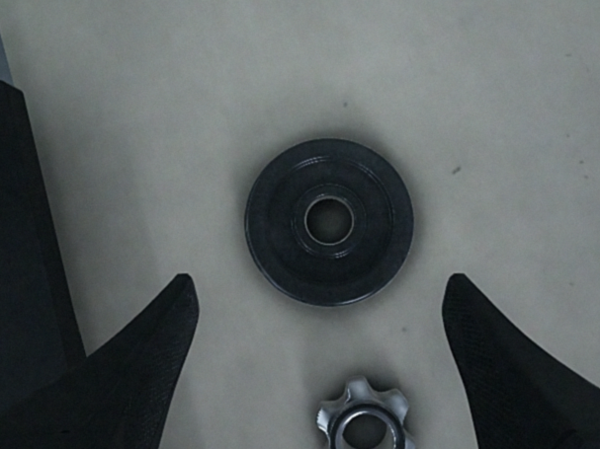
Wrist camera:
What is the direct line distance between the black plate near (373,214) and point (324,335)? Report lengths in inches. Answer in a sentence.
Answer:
The 3D distance between the black plate near (373,214) and point (324,335) comes to 2.8 inches.
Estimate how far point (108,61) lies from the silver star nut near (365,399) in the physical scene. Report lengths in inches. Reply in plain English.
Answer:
Straight-line distance, the silver star nut near (365,399) to point (108,61): 9.5 inches.
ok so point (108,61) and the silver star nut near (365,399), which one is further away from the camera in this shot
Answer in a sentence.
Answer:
When point (108,61) and the silver star nut near (365,399) are compared by camera distance, the farther is point (108,61).
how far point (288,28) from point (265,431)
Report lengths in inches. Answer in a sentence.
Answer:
Going straight from point (288,28) to point (265,431) covers 9.2 inches.
